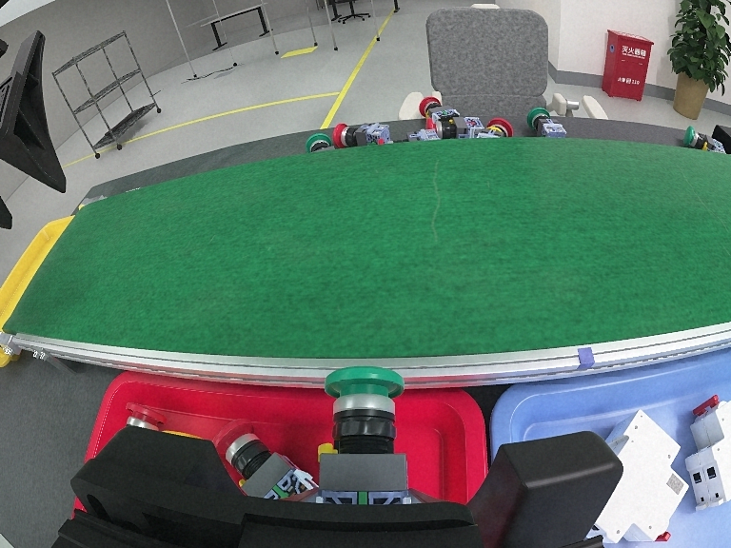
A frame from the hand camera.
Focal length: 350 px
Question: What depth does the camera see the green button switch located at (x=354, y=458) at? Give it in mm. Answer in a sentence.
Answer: It's about 131 millimeters away.

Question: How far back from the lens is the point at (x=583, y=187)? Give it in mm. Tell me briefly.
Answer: Depth: 280 millimeters.

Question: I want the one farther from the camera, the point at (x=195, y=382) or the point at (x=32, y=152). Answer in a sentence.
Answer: The point at (x=195, y=382) is deeper.

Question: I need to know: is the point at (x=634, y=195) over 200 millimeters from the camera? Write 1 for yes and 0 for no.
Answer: 1

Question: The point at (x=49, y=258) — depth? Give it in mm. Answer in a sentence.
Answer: That's 379 millimeters.

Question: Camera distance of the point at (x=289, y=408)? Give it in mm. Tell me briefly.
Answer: About 242 millimeters.

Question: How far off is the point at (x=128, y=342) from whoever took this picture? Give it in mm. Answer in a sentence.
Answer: The point at (x=128, y=342) sits about 250 millimeters away.

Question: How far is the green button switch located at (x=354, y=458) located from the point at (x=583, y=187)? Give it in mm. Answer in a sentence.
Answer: It comes to 301 millimeters.

